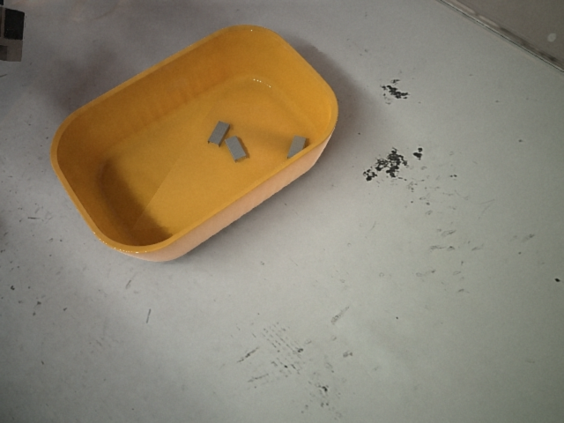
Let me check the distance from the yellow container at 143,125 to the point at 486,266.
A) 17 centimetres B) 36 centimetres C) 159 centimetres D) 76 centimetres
B
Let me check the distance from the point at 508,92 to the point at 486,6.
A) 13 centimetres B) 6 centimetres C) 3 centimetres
A
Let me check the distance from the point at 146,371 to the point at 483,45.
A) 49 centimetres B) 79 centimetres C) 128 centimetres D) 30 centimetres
A
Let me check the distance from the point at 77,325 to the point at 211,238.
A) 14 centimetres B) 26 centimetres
A
